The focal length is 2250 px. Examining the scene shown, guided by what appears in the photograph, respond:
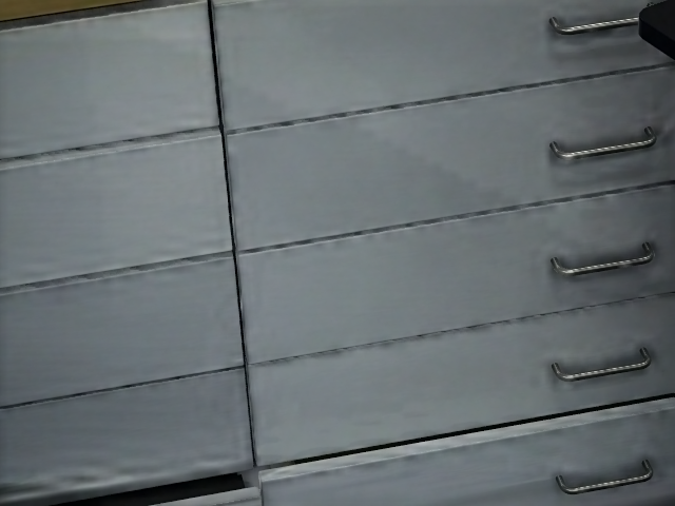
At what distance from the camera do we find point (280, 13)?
2.16 m

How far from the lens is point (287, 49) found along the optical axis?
218.3 cm

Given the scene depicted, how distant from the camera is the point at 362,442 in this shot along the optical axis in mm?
2474

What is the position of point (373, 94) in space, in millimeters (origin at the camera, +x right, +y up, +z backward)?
(36, 157, -2232)

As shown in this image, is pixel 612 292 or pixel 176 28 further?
pixel 612 292

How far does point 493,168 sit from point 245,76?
0.947ft

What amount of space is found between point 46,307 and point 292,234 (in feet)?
0.85

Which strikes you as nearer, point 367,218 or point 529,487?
point 367,218

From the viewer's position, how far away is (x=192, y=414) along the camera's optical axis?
240.0cm

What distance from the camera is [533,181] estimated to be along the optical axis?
2.33m

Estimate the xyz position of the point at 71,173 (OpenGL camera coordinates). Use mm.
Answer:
(-262, 78, -2211)

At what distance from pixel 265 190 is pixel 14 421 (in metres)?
0.37

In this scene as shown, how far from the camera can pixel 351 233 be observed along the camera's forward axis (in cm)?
232.2

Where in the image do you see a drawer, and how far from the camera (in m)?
[171,305], 2.316 m

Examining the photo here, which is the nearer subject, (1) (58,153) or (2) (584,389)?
(1) (58,153)

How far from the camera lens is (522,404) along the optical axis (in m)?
2.49

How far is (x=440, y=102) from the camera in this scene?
2.25 meters

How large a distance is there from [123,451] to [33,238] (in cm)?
29.0
